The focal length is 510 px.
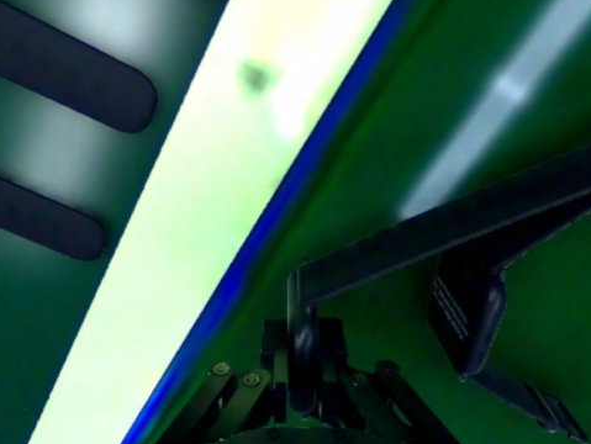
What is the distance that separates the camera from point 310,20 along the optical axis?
152 mm

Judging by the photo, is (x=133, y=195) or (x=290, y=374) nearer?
(x=290, y=374)

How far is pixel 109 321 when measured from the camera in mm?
205

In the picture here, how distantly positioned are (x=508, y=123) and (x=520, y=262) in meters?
0.057

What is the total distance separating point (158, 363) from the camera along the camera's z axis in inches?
8.54

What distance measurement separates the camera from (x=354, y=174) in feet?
0.592

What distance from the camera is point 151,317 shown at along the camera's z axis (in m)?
0.205

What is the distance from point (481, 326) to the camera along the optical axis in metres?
0.165

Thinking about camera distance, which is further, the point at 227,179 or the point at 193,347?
the point at 193,347

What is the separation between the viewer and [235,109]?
164 millimetres

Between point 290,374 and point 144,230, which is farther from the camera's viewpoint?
point 144,230

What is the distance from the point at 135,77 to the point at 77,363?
128 mm

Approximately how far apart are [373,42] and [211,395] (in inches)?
4.47

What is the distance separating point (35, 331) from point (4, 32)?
0.388ft

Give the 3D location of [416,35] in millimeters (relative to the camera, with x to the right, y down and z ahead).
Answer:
(36, -55, 159)

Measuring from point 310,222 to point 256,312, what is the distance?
48 millimetres

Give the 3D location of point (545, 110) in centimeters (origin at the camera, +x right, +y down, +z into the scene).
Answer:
(8.0, -3.5, 17.1)

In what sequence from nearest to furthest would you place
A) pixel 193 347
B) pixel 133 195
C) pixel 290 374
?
pixel 290 374
pixel 133 195
pixel 193 347

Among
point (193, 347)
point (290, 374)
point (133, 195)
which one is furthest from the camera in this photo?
point (193, 347)

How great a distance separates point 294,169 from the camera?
0.180 meters

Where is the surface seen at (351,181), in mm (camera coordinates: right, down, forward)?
(19, -14, 182)

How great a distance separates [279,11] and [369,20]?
2.6cm

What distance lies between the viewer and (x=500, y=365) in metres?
0.226
